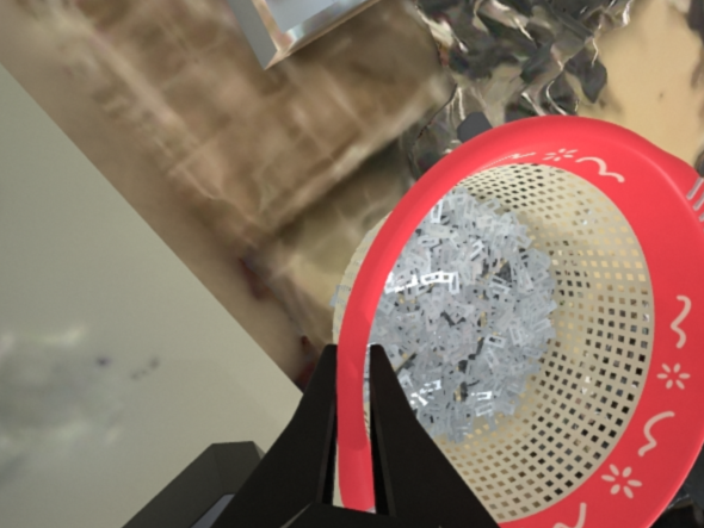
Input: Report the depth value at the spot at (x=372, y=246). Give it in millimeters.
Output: 131 mm
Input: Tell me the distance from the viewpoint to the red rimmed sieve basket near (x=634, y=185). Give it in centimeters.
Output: 17.2 cm
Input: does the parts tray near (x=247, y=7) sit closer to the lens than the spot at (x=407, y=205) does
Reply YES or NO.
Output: NO
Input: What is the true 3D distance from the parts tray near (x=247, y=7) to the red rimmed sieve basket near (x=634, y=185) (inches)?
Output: 6.7 in
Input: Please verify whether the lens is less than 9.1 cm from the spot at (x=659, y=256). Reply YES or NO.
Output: NO
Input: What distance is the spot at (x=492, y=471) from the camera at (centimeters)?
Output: 21.2 cm
